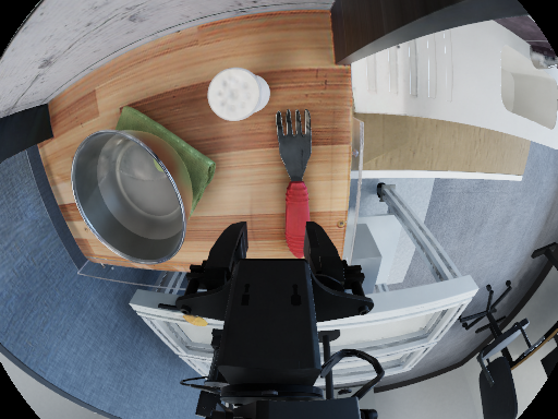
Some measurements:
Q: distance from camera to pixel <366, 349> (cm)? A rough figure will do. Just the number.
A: 40
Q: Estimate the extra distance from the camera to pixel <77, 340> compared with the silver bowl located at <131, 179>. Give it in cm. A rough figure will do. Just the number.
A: 6
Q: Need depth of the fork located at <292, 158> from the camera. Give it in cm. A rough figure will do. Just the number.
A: 17
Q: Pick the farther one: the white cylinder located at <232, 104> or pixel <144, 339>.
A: pixel <144, 339>
